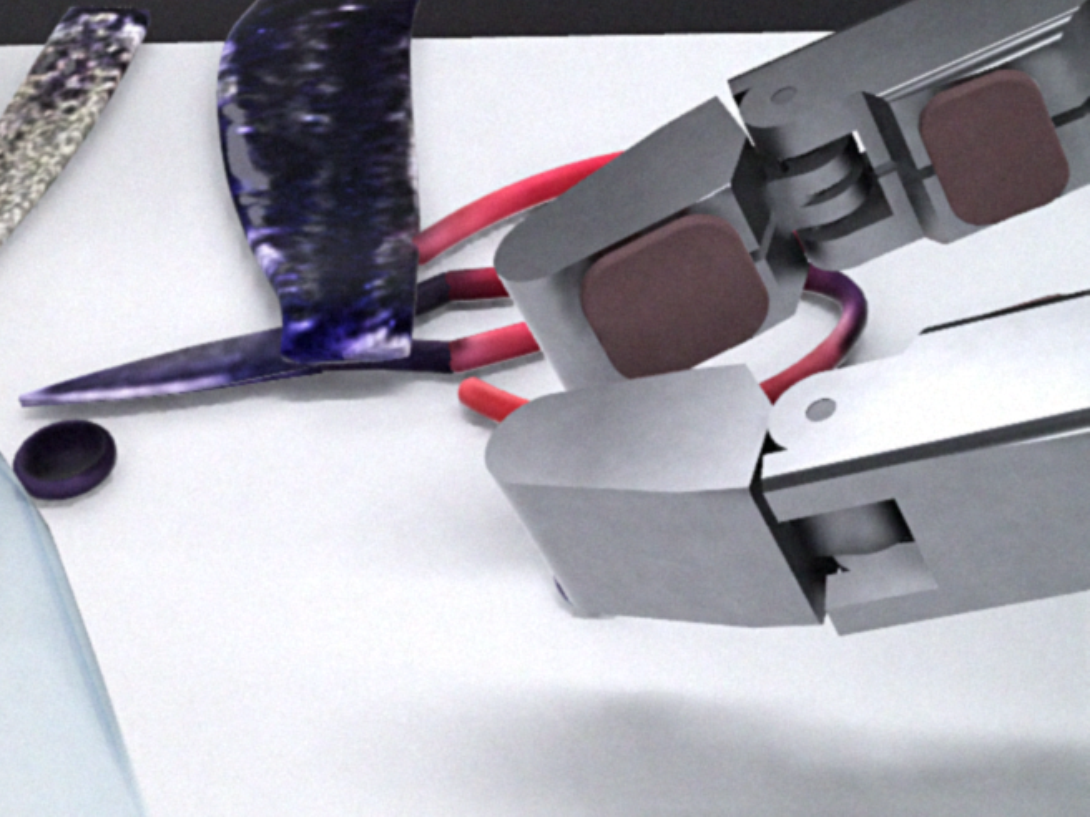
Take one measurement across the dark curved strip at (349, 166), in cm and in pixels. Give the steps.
True span ≈ 4.7 cm
Endpoints: (224, 165), (418, 168)
Span in pixels = √((418 − 224)² + (168 − 165)²) = 194 px
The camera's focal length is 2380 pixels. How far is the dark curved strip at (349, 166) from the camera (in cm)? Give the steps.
Depth = focal length × true span ÷ span in pixels = 2380 × 4.7 ÷ 194 = 57.7 cm
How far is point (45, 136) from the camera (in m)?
0.61
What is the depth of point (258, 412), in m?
0.52
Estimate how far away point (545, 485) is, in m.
0.38
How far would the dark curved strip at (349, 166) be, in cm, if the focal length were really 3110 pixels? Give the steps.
Depth = focal length × true span ÷ span in pixels = 3110 × 4.7 ÷ 194 = 75.3 cm
